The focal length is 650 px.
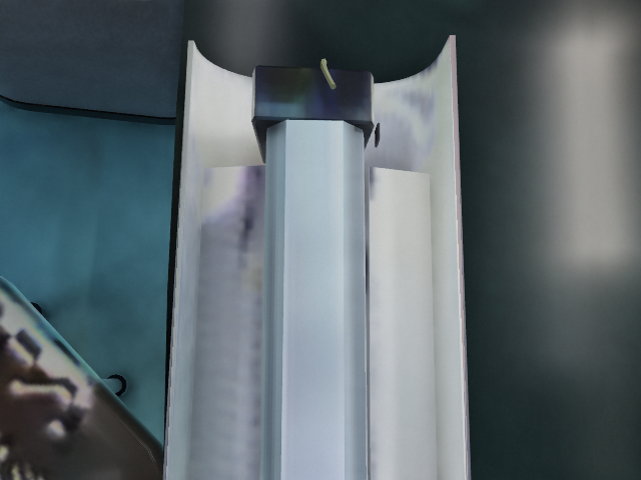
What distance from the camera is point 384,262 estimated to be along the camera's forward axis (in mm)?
245

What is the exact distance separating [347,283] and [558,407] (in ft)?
0.417

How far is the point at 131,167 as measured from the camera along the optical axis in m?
1.023

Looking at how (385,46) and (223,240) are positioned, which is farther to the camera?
(385,46)

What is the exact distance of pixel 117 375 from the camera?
933mm

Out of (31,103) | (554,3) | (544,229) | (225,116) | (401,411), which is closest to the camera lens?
(401,411)

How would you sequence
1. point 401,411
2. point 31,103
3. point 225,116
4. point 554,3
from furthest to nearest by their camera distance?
point 31,103 → point 554,3 → point 225,116 → point 401,411

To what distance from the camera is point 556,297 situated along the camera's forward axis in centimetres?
28.3

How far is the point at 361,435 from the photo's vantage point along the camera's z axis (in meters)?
0.202

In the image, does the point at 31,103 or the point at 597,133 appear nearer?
the point at 597,133

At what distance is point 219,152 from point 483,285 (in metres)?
0.125

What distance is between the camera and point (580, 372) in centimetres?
27.8

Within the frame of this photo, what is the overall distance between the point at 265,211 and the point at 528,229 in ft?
0.431

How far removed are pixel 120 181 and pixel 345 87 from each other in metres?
0.858

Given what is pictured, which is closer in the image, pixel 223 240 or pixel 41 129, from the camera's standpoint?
pixel 223 240

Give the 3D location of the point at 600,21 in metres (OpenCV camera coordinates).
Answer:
(0.136, -0.107, 0.316)

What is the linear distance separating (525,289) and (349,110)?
0.395 ft

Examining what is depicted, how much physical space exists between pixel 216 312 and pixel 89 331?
0.790m

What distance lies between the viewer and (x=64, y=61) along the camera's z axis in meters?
0.838

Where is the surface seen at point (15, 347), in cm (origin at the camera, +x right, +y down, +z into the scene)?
(-27.1, 9.6, 57.6)

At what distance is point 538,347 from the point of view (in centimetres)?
27.7

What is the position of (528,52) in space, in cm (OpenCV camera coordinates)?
(9.8, -8.9, 30.6)

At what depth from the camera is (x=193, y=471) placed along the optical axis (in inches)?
9.11
